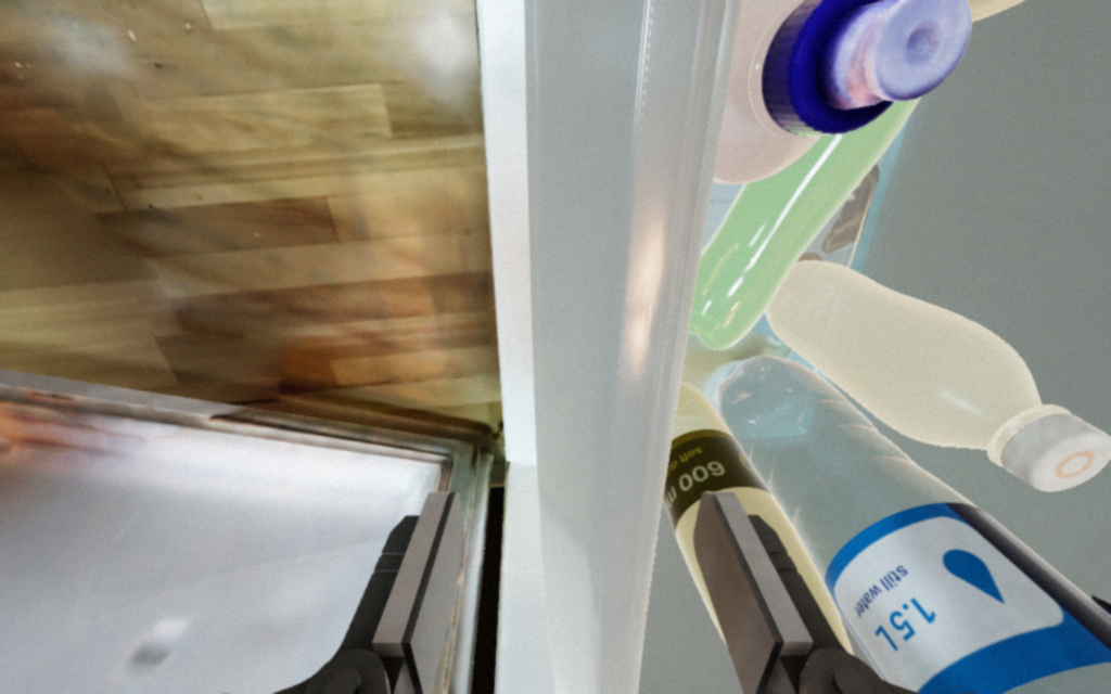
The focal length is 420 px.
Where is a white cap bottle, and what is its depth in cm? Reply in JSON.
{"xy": [920, 386], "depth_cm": 19.0}
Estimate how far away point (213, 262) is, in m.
0.385
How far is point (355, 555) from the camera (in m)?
0.328
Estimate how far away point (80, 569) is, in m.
0.275
